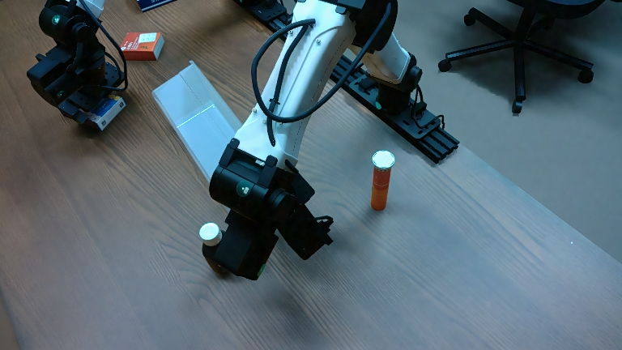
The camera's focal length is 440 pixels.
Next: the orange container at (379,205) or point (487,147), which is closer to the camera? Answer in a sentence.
Checking the orange container at (379,205) against point (487,147), the one with less depth is the orange container at (379,205).

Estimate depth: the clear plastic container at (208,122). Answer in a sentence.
The clear plastic container at (208,122) is at a depth of 76.3 centimetres.

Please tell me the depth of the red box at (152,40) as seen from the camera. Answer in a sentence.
From the lens, the red box at (152,40) is about 105.4 centimetres away.

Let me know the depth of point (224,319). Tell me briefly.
Looking through the camera, point (224,319) is about 68.9 centimetres away.

